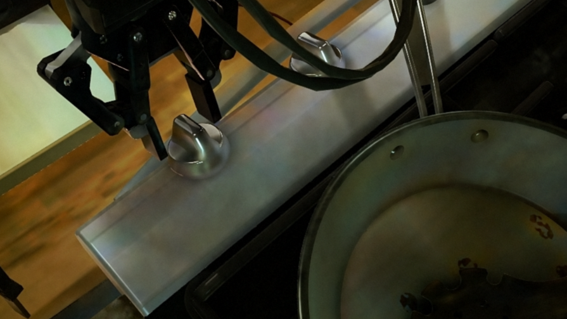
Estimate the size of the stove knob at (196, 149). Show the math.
Physical span ≈ 4.9 cm
Opposite edges: (169, 140), (228, 161)
Apparent span = √((228 - 169)² + (161 - 140)²) = 63 px
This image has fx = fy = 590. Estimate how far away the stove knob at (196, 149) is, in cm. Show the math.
Depth = focal length × physical span / apparent span = 590 × 4.9 / 63 = 45.9 cm
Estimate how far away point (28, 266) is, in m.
1.33
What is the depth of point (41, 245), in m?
1.35
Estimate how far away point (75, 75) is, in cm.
33.9
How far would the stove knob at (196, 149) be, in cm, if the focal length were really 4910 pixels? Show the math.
Depth = focal length × physical span / apparent span = 4910 × 4.9 / 63 = 381.9 cm
